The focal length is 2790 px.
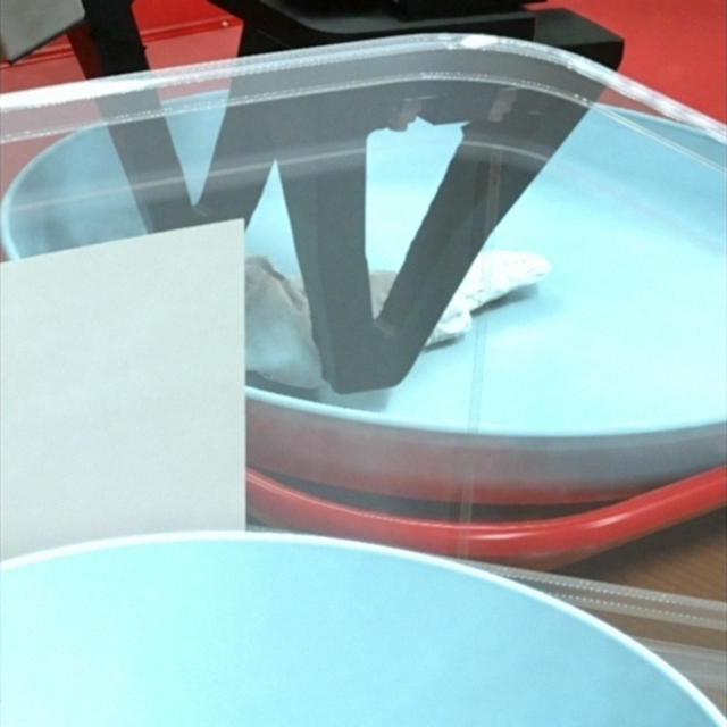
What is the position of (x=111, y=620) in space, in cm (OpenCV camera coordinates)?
(-3.3, 3.4, 37.1)

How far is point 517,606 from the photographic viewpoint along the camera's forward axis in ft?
1.20

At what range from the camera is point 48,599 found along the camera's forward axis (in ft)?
1.20

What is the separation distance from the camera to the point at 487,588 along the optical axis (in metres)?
0.37

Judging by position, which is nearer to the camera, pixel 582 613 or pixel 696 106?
pixel 582 613

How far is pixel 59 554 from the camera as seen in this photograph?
0.37 meters

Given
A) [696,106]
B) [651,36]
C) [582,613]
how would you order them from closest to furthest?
[582,613]
[696,106]
[651,36]

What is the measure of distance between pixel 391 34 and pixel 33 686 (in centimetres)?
14.9

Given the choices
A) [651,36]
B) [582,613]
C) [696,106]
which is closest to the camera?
[582,613]

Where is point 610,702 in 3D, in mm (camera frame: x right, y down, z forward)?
(32, 44, 358)

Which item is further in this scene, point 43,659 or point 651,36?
point 651,36

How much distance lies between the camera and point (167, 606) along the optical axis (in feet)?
1.23

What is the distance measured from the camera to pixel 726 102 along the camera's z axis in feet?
2.41

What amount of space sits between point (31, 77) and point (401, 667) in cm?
36.5

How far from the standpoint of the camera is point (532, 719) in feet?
1.20

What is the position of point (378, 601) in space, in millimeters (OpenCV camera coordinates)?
(2, 32, 374)

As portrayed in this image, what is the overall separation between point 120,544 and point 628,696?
0.229ft

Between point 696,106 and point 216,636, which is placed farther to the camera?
point 696,106

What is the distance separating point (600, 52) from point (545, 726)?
16.8cm

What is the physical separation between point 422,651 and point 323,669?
0.01 metres

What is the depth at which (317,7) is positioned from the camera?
1.560 ft

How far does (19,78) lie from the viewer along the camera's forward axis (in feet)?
2.32

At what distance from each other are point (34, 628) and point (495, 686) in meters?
0.06
